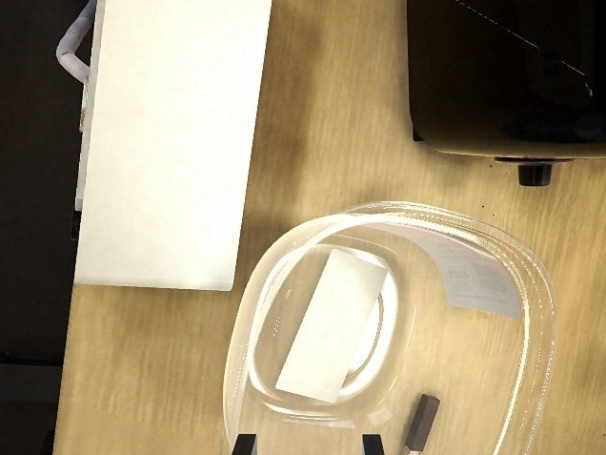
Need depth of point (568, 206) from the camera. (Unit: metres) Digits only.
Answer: 0.412
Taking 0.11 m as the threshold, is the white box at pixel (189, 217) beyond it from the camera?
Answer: Yes
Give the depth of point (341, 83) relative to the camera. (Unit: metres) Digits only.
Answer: 0.330
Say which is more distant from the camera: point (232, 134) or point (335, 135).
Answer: point (335, 135)
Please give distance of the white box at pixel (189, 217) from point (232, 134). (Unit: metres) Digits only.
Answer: 0.047
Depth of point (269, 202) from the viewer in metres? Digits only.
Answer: 0.325
